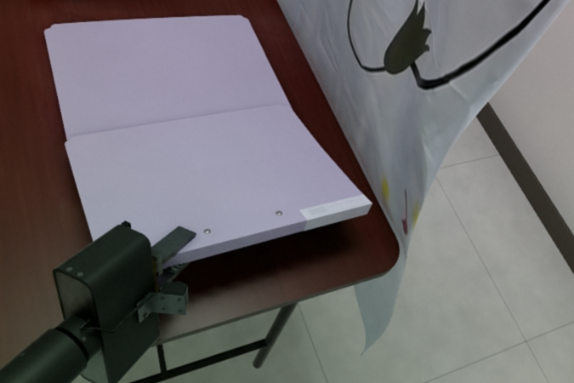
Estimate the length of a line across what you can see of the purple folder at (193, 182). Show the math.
Actual span ~ 31.6 cm
Endpoints: (84, 212), (321, 148)
Span in pixels = sqrt((321 - 84)**2 + (212 - 148)**2) = 245 px
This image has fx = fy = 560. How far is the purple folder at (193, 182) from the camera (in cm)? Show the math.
Depth = focal length * actual span / span in pixels = 560 * 31.6 / 245 = 72.2 cm
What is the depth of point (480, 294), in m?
1.657
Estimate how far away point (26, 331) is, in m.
0.624
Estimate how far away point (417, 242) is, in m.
1.700
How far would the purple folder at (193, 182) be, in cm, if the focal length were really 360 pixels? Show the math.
Depth = focal length * actual span / span in pixels = 360 * 31.6 / 245 = 46.4 cm
